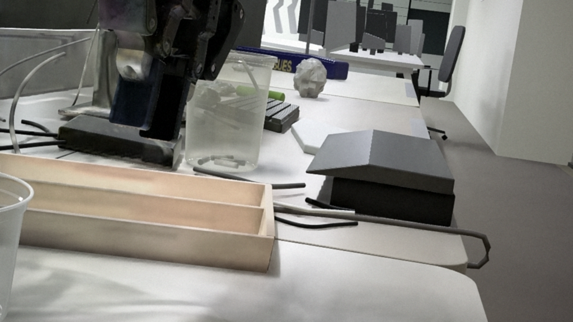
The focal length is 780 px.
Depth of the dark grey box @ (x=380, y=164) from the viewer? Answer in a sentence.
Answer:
The dark grey box @ (x=380, y=164) sits about 30.8 in away.
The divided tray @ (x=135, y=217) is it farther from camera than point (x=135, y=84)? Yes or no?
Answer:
Yes
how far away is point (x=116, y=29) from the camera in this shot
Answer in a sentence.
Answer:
The depth is 15.3 in.
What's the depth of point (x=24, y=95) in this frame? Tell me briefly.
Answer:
Somewhere near 53.9 in.
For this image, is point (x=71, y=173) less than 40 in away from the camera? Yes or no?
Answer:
Yes
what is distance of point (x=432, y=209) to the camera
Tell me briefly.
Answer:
Roughly 30.5 in from the viewpoint.
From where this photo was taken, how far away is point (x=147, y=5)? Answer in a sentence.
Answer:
It's 15.0 in away.
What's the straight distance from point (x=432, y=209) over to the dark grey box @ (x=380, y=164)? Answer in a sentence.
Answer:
It's about 2.7 in.
